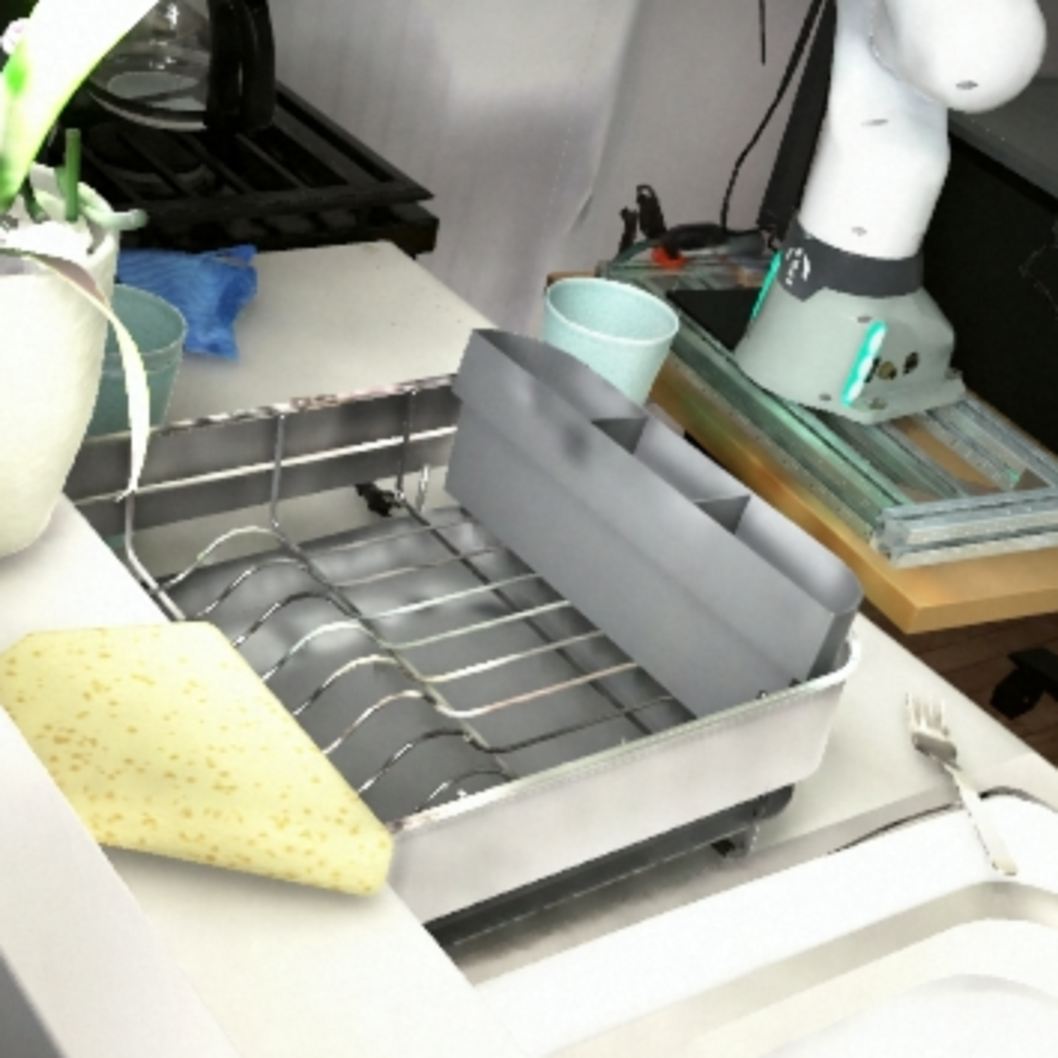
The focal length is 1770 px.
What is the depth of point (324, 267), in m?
1.437
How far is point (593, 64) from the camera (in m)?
2.633
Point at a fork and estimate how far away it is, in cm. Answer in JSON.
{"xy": [999, 853], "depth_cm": 94.5}
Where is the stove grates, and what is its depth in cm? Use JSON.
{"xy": [387, 186], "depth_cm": 150.9}
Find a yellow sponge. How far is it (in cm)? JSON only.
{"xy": [177, 781], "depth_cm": 47.4}
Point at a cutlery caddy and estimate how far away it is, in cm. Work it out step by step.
Position in the image: (736, 602)
Opposite edges: (574, 603), (693, 447)
Span in pixels = sqrt((693 - 574)^2 + (603 - 447)^2) = 196 px
Actual span: about 10.8 cm
Distance = focal length * actual span / span in pixels = 1770 * 10.8 / 196 = 97.5 cm
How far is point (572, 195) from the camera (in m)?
2.770
